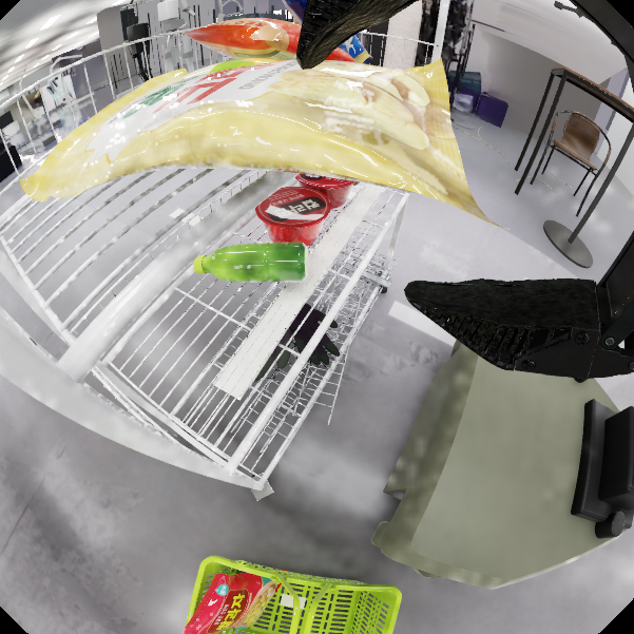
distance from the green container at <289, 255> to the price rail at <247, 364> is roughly 16.0 cm
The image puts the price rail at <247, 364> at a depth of 37.0 cm.
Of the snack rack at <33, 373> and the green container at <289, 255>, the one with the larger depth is the green container.
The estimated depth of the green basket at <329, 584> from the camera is 33.4 cm.
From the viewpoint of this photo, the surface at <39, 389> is 6.5 cm away.
